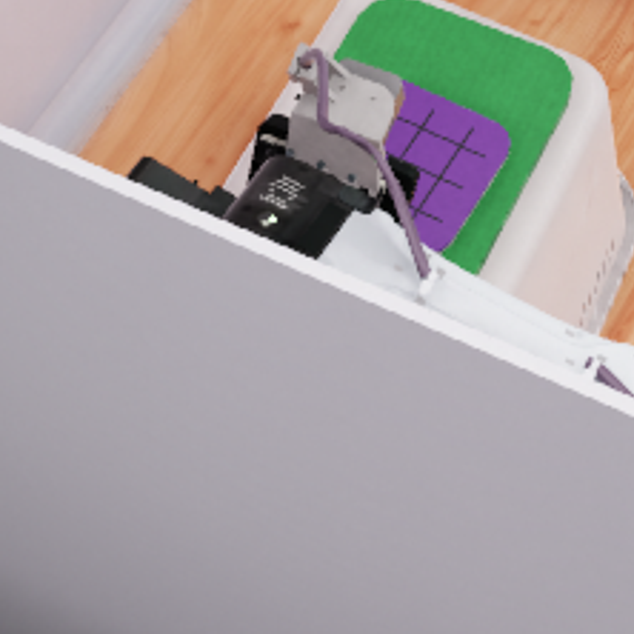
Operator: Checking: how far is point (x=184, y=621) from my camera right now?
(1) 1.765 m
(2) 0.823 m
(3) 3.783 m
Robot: 2
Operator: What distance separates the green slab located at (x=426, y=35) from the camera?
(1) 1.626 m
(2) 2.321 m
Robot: 1
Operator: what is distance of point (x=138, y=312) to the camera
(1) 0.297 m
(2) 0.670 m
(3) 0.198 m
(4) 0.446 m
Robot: 2
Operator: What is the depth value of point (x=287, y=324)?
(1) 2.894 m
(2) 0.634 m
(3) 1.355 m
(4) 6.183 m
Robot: 2
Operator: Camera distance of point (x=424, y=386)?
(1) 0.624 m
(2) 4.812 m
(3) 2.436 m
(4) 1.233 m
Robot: 1
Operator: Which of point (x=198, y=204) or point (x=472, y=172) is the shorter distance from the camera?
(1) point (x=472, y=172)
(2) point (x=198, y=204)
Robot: 2
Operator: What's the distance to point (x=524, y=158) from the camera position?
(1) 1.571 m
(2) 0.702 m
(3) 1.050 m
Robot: 1
